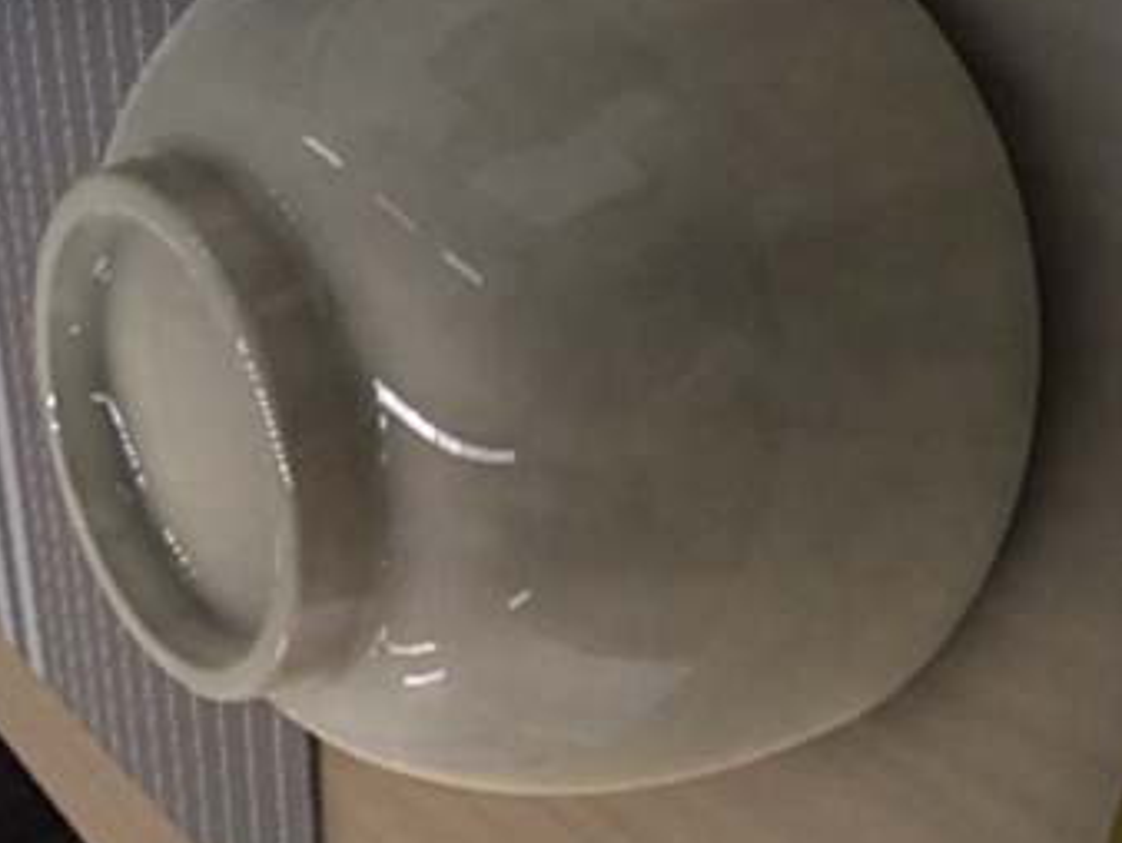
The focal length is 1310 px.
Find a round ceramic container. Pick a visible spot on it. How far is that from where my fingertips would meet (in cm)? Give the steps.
Where the fingertips would meet: at (463, 809), depth ≈ 9.3 cm
Round ceramic container: at (419, 346), depth ≈ 11.4 cm
Ahead = object depth − fingertip depth = 11.4 − 9.3 = 2.1 cm
Right of the fingertips ≈ -0.3 cm
Down from the fingertips ≈ -3.4 cm
Straight-line distance = √(ahead² + right² + down²) = √(2.1² + (-0.3)² + (-3.4)²) = 4.0 cm
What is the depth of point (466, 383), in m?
0.11
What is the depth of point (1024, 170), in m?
0.12
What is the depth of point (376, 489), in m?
0.12
